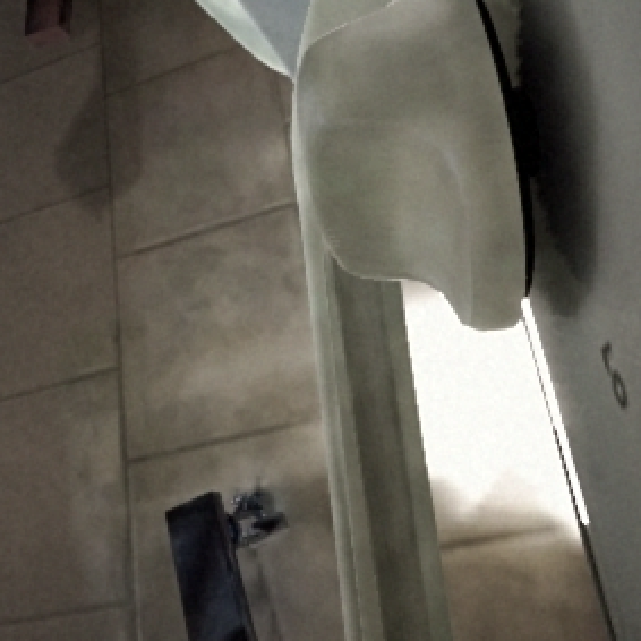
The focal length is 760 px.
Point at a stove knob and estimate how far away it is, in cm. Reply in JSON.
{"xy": [417, 96], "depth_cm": 7.9}
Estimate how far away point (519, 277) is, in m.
0.083
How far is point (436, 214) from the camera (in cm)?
8.8
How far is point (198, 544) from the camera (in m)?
0.831
